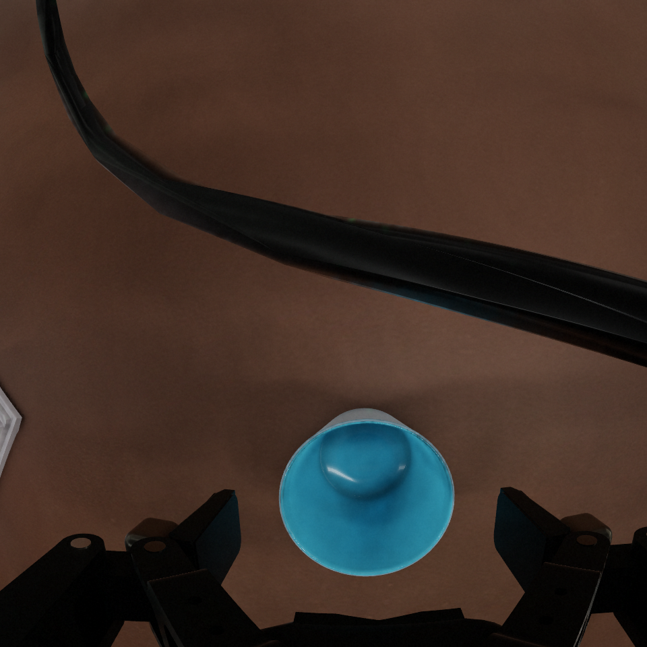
Would moving the gripper 15 centimetres in its pointing direction leave it still before point column 600, row 20? Reply YES or NO. -> NO
How far is the cup from the end effector fingertips? No need to be exact. Tell me briefly. -> About 10 centimetres.
Where's point column 547, row 352 relative to you, gripper frame, all three ways? No need to be exact. Tell me briefly. -> It needs 12 centimetres to the right, 5 centimetres up and 10 centimetres forward.
